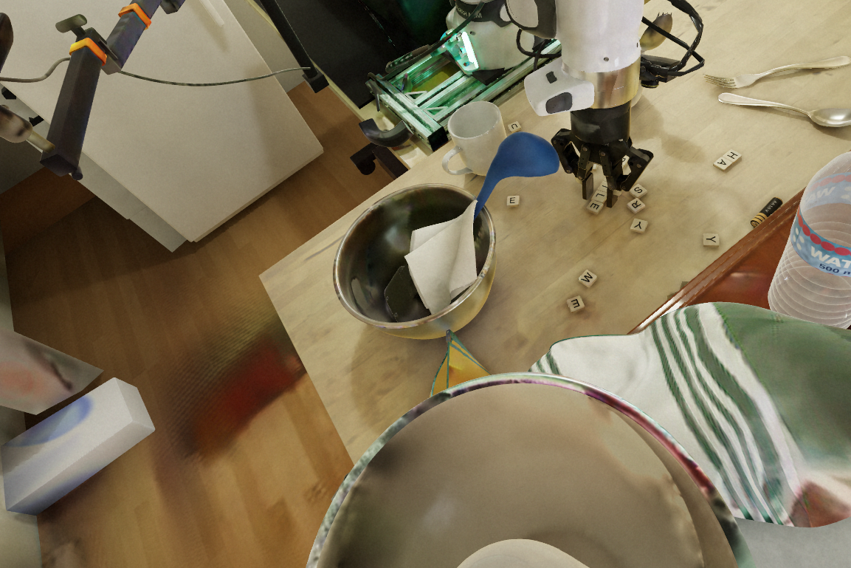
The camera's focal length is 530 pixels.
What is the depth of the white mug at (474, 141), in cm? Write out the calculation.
Physical span ≈ 11.2 cm
Edges: (470, 172), (481, 101)
Apparent span = sqrt((481 - 470)^2 + (172 - 101)^2) = 72 px
Depth = focal length * physical span / apparent span = 530 * 11.2 / 72 = 82.4 cm
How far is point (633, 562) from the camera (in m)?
0.376
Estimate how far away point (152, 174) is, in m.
2.023
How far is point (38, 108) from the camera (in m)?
1.696
